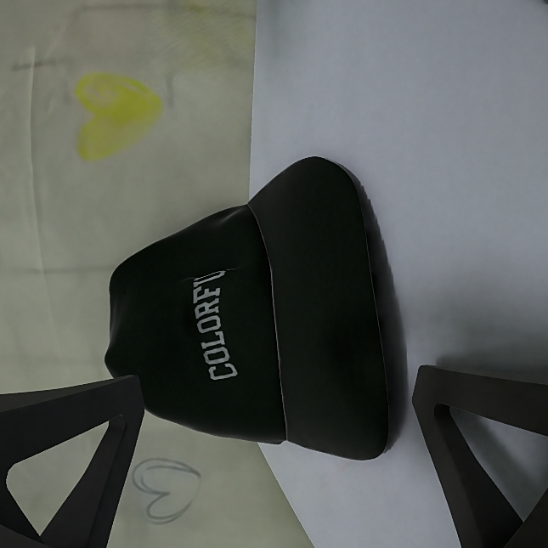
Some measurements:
Question: Give me the direct distance from the point at x=219, y=229 to the black cap near x=247, y=333. Reply in plain English.
Answer: It comes to 77mm.

Question: What's the z-distance of the point at x=272, y=14 from the camera? Reply in plain English.
Answer: It's roughly 187mm from the lens.

Question: Need depth of the black cap near x=247, y=333 from the camera. Reply in plain English.
Answer: Depth: 182mm.

Question: Compare the depth of the point at x=219, y=229 and the point at x=148, y=379. Which is farther? Reply in plain English.
Answer: Looks like the point at x=219, y=229.

Question: distance camera the point at x=420, y=401
Reply in plain English.
Answer: I'd say 88mm.

Question: Next, the distance between the point at x=307, y=6 and the point at x=272, y=14. Reply in plain English.
Answer: Close to 61mm.

Question: How far away does the point at x=307, y=6 sit from the point where this was shot? Reply in plain English.
Answer: About 143mm from the camera.

Question: For the log: distance between the point at x=420, y=401 and the point at x=438, y=50? Reply in plain English.
Answer: It's about 115mm.

